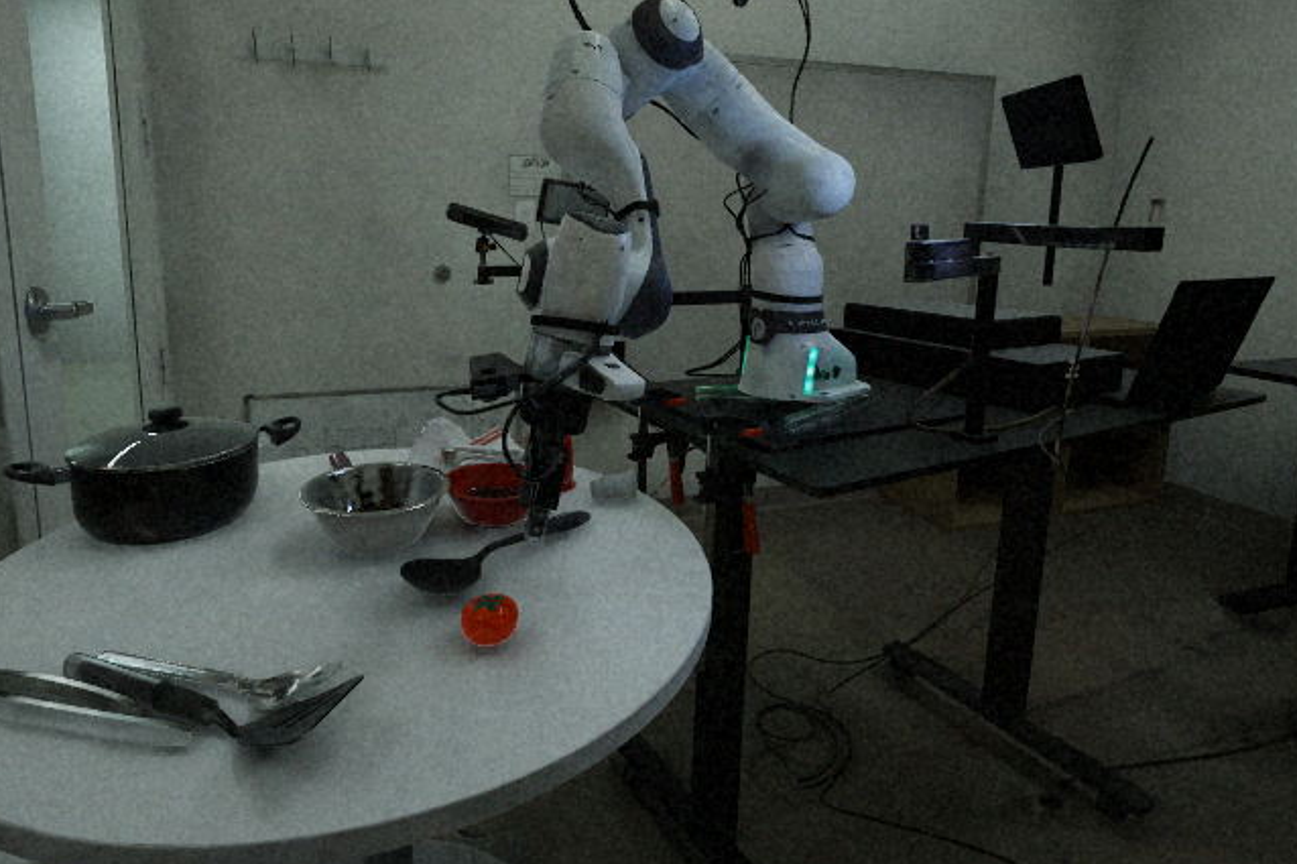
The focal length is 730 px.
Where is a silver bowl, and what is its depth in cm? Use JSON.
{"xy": [407, 482], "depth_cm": 107.4}
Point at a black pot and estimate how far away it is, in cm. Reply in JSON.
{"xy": [145, 499], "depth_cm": 95.0}
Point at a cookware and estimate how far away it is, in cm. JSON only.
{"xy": [186, 438], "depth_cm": 102.0}
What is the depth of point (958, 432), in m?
1.112
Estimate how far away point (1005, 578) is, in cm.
162.3
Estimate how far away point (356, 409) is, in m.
2.436
